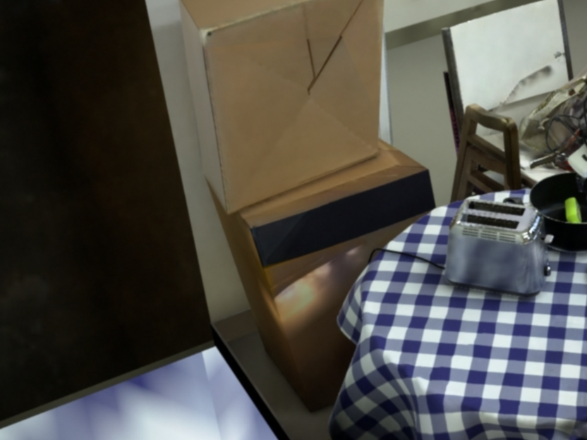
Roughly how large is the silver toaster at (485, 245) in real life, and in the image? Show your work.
Real size ≈ 24.7 cm
Endpoints: (448, 241), (548, 254)
Apparent size = √((548 - 448)² + (254 - 241)²) = 101 px
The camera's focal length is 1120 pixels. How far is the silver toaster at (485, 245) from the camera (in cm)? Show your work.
Depth = focal length · real size / apparent size = 1120 · 24.7 / 101 = 273.9 cm
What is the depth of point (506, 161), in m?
3.373
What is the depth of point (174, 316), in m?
3.715
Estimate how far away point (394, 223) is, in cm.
326.8
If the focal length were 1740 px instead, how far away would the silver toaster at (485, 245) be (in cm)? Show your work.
Depth = focal length · real size / apparent size = 1740 · 24.7 / 101 = 425.5 cm
